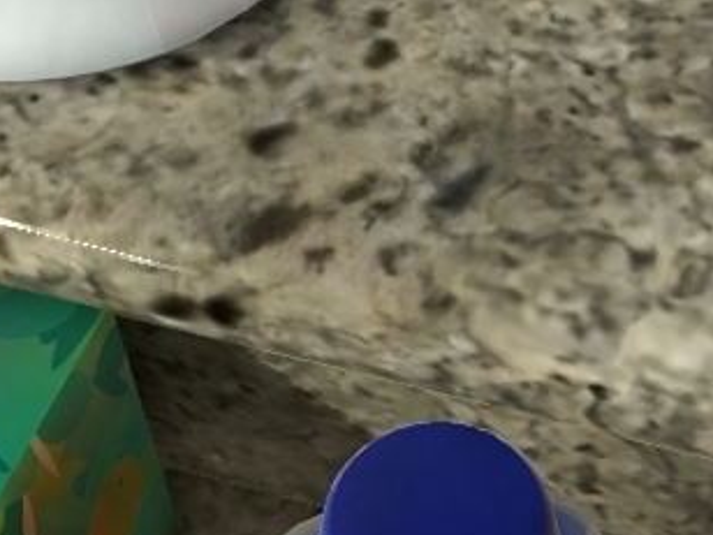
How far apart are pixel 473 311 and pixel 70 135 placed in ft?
0.316

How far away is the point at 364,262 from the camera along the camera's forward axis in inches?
9.78

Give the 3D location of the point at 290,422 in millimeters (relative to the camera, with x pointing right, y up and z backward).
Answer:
(-16, -39, -311)

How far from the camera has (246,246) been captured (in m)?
0.254

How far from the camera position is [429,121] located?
0.888ft

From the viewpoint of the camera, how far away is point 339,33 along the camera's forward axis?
29.0 centimetres

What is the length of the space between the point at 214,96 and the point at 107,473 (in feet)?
0.295

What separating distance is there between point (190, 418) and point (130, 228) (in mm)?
82

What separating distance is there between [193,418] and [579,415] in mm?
119

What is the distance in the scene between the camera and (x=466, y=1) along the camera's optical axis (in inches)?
11.59

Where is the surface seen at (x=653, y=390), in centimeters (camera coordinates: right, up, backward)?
(5.7, -2.3, -23.4)

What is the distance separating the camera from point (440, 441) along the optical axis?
0.149 metres

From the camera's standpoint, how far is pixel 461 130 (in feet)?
0.880

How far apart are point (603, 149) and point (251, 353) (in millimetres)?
93

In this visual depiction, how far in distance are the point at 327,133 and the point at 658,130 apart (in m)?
0.071

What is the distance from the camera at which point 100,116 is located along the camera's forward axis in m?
0.277

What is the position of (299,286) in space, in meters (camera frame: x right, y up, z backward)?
(-0.011, -0.004, -0.251)

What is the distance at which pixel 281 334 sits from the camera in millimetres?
257
